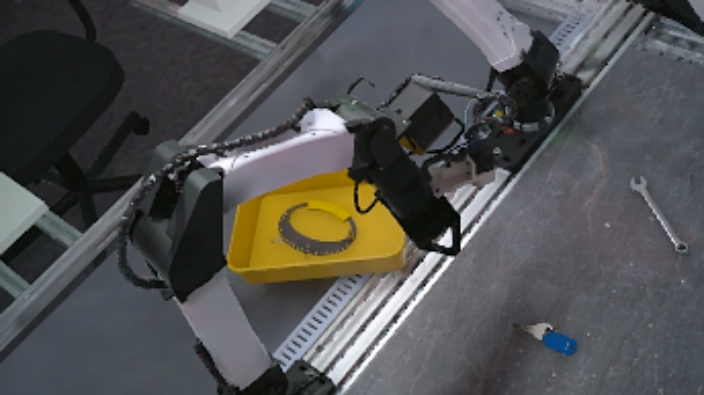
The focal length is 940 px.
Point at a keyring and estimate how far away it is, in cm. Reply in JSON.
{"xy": [310, 246], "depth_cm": 140.6}
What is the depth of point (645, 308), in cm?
119.2
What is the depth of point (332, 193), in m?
1.471
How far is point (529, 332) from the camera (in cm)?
121.2
